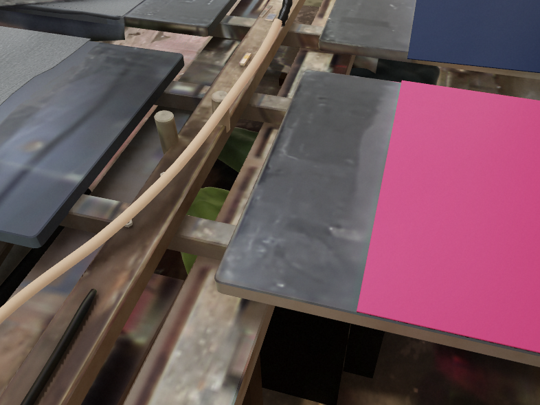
Query: In this picture, how far from the camera is the surface at (189, 190)?
Result: 57.8 cm.
Query: What distance is the surface at (137, 234) from the camera at?
Result: 52.9 cm.
Query: Give the depth of the cylindrical pin near (161, 117) relative to the camera.
Result: 60.7 cm.
Query: If I'm looking through this camera, how far away is the surface at (10, 395)?
Result: 41.4 cm.
